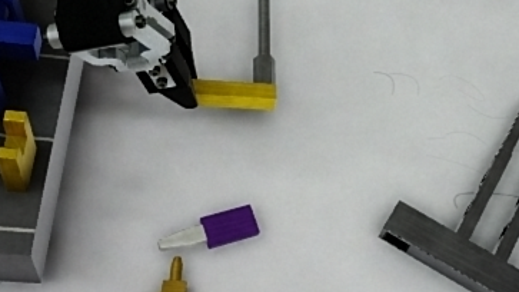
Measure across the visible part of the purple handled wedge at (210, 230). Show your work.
Real size ≈ 5.2 cm
Endpoints: (158, 246), (255, 218)
Apparent size = sqrt((255 - 158)^2 + (246 - 218)^2) = 101 px
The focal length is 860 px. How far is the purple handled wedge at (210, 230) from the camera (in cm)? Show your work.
Depth = focal length * real size / apparent size = 860 * 5.2 / 101 = 44.3 cm
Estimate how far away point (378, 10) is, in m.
0.555
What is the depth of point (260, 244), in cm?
46.2
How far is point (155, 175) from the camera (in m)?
0.468
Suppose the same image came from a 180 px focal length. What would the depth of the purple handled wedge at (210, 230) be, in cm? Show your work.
Depth = focal length * real size / apparent size = 180 * 5.2 / 101 = 9.3 cm
